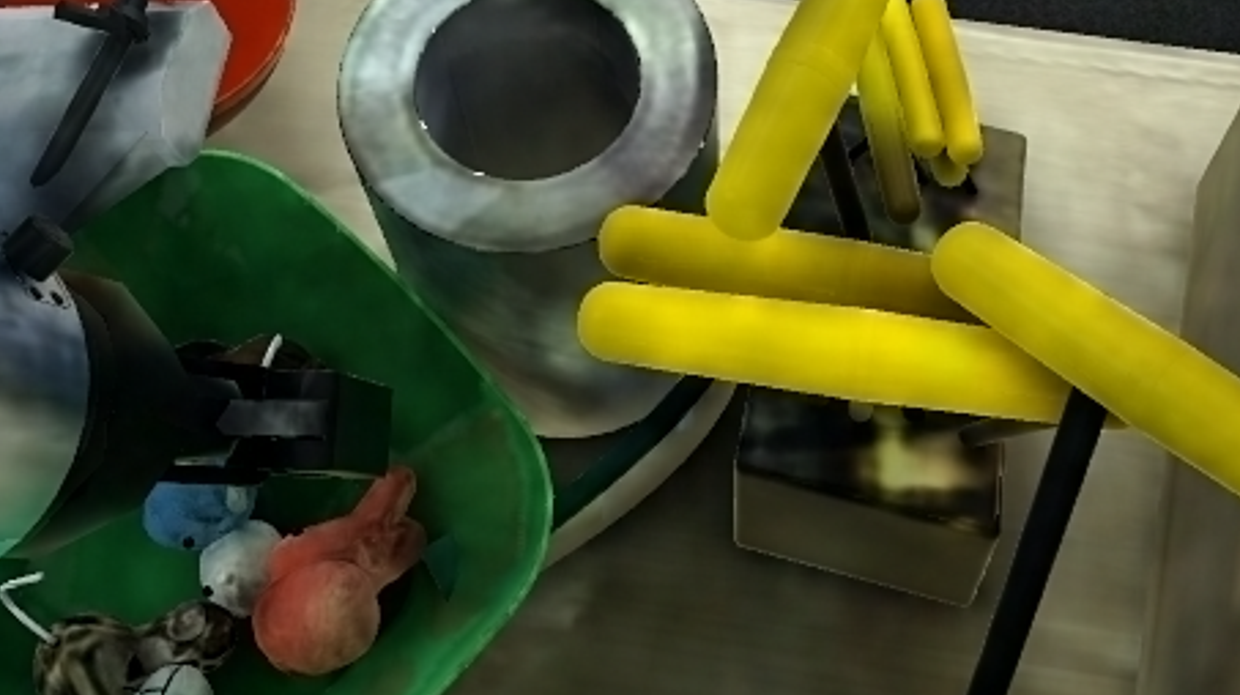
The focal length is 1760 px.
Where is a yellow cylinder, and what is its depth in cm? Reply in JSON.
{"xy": [721, 340], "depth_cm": 39.1}
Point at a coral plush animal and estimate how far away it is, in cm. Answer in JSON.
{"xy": [299, 614], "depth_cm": 53.3}
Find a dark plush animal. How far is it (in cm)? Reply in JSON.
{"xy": [116, 658], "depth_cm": 52.6}
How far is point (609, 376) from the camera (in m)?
0.554
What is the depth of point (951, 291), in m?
0.389
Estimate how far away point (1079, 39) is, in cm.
67.0
